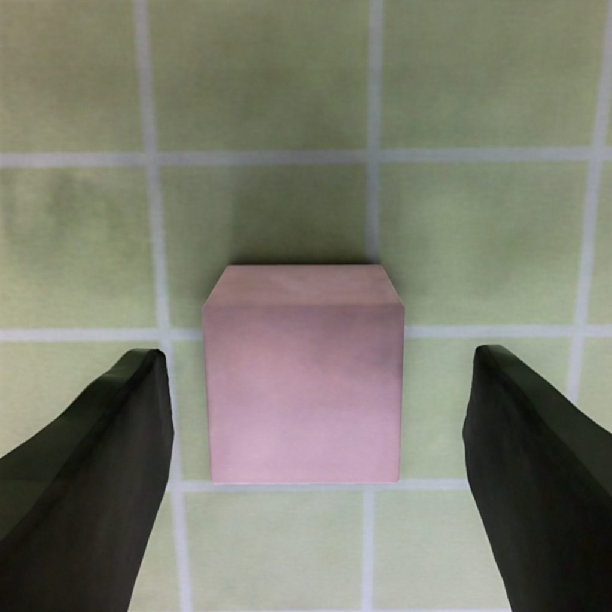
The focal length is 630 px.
So is the light pink cube at pixel [284, 337] further from the camera than 2 inches, would you say? Return a boolean.
True

Distance between the light pink cube at pixel [284, 337] and the surface at [578, 126] please
Measure in inches.
3.1 inches

Given the surface at [295, 562] and the surface at [578, 126], return the one farther from the camera.
The surface at [295, 562]

Estimate the distance between the camera and the surface at [566, 307]. Measure in inches.
5.7 inches

Okay, the surface at [335, 294] versus the surface at [124, 396]: which one's closer to the camera?
The surface at [124, 396]

The surface at [5, 151] is how far from the camera (inches)?
5.3 inches

What distance is the surface at [312, 142] from the camera at (inches)?
5.3 inches

